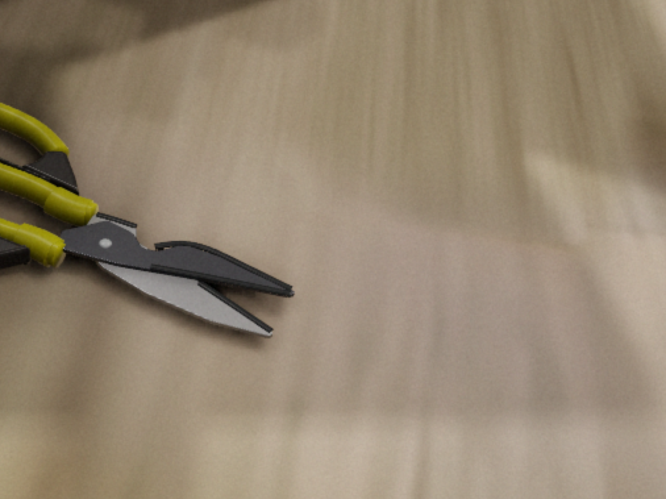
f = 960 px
- camera-to-point at (x=265, y=466) distance: 0.363 m.
- the point at (x=252, y=5) depth: 0.568 m.
- d(the point at (x=520, y=423), the point at (x=265, y=466)): 0.110 m.
- the point at (x=407, y=288) z distance from camera: 0.438 m.
- the point at (x=520, y=423) depth (from camera): 0.399 m.
